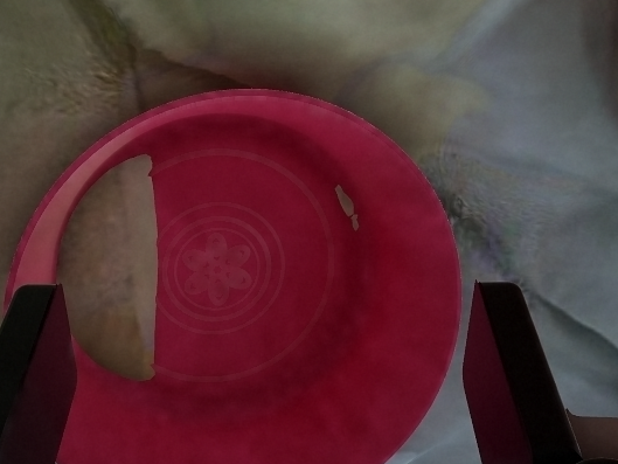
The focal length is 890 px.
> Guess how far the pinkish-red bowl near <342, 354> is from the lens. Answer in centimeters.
28.2 cm
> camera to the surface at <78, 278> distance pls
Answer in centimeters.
25.6 cm
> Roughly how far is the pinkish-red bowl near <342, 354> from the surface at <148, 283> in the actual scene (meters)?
0.065 m
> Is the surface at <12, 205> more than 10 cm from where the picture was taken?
yes
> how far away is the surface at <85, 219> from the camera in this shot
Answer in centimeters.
25.2 cm
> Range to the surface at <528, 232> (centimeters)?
28.3 cm
